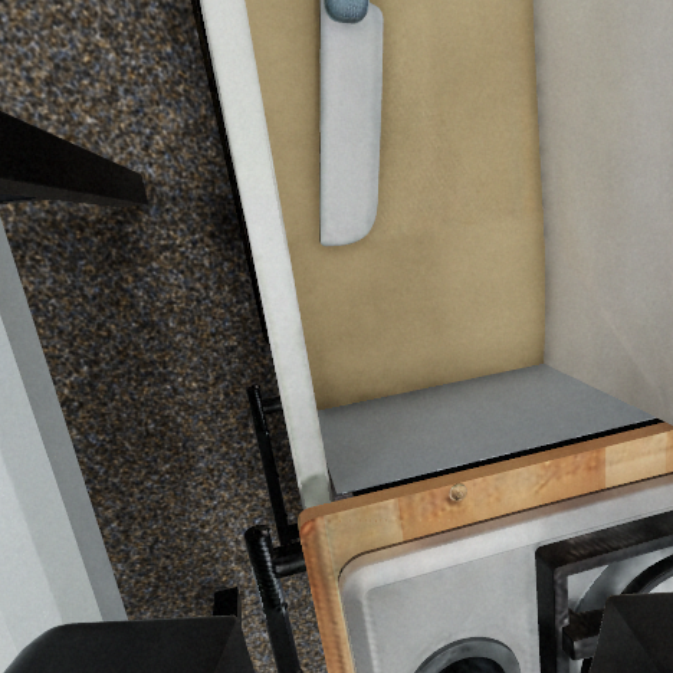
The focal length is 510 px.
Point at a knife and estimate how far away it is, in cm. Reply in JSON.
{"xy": [347, 179], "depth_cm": 24.9}
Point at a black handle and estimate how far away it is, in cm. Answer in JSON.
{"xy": [275, 606], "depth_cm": 29.1}
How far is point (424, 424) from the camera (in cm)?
25.0
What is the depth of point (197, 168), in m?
0.622
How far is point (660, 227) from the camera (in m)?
0.204
